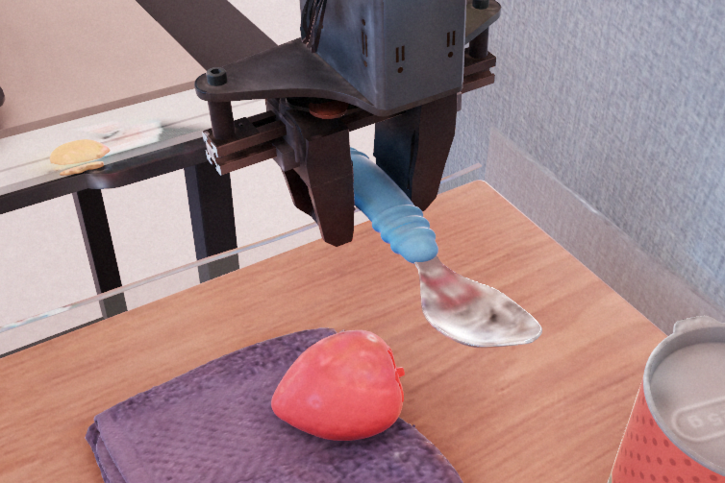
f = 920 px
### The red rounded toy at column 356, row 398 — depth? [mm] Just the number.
314

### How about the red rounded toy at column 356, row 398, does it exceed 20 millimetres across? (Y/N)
Y

